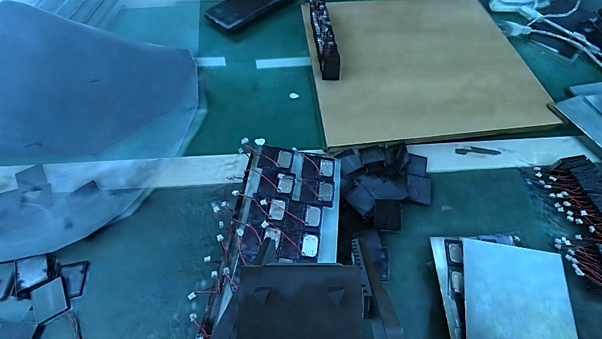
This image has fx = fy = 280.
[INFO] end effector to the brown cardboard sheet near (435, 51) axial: 0.286 metres.
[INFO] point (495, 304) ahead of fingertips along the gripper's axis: 0.035 metres.
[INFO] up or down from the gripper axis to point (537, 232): Down.
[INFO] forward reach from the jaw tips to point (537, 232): 0.106 metres.
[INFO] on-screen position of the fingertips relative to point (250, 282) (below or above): Above.
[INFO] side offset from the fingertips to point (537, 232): Right: 0.228 metres.
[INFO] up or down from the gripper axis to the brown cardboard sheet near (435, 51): Up.
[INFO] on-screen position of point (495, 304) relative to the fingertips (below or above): Below.
